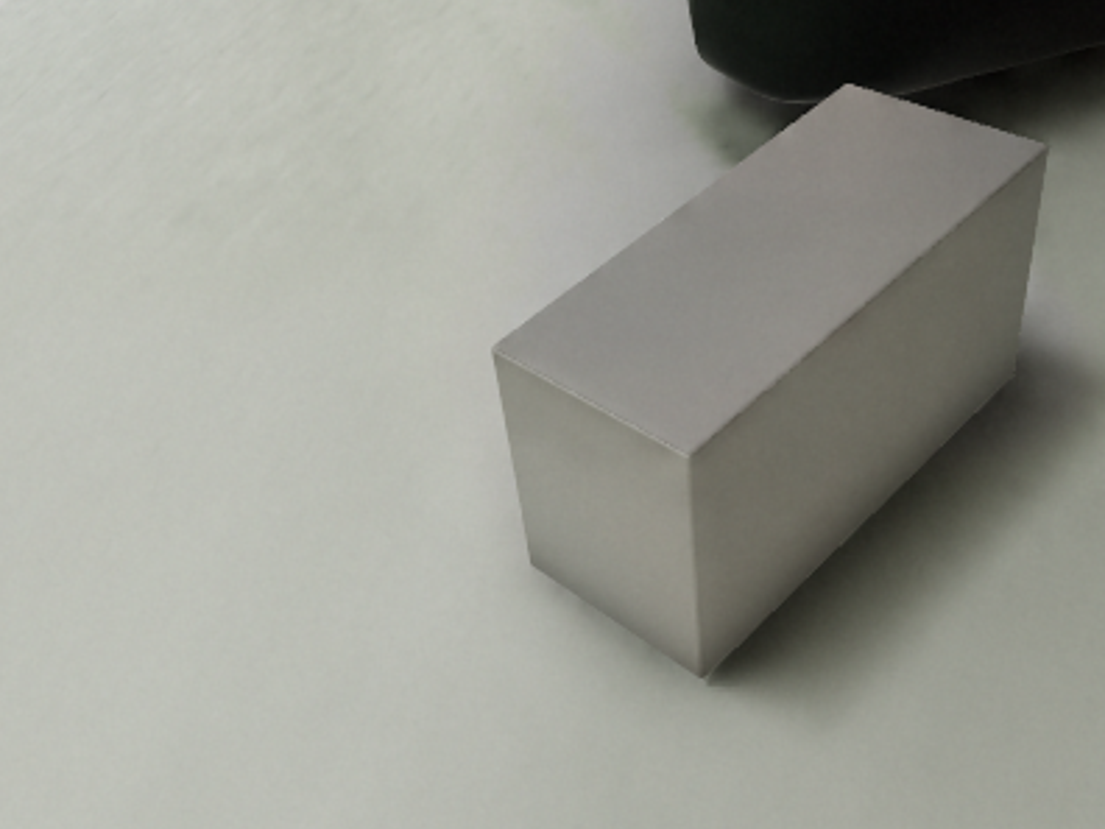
How long do you think the small white box near (x=685, y=434) is? About 10.7cm.
Give me the range from the camera to the small white box near (x=685, y=434). I'd estimate 19.0cm.
